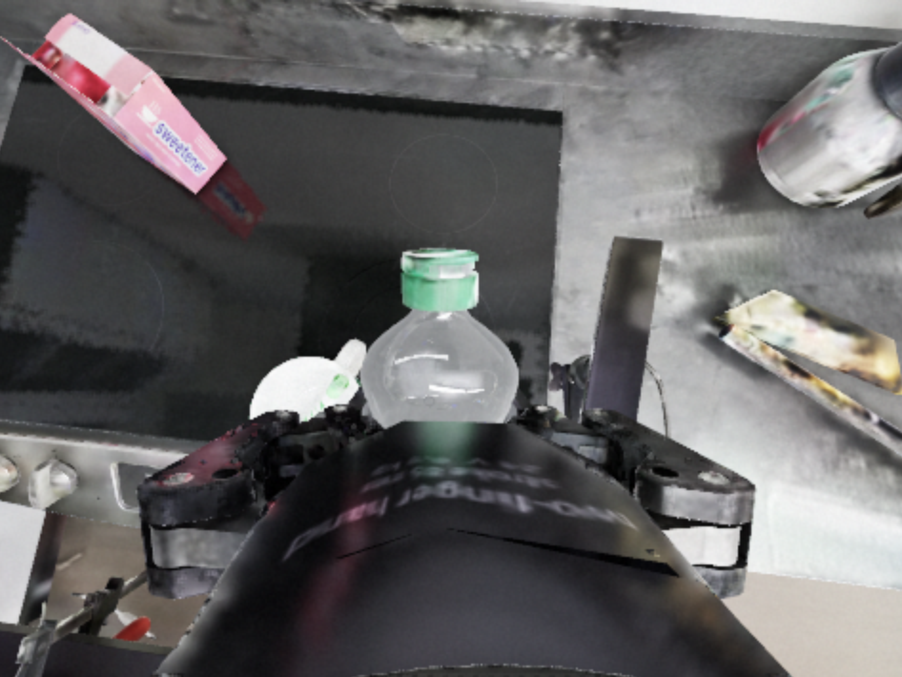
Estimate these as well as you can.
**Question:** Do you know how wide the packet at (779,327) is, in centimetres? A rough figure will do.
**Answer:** 7 centimetres

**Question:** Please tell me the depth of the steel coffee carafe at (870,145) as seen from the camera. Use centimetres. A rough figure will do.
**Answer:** 46 centimetres

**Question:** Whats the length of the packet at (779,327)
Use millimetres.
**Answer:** 208 millimetres

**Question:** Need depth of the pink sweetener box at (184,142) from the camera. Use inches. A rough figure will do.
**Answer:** 20 inches

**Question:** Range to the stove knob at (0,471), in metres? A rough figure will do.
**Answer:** 0.50 metres

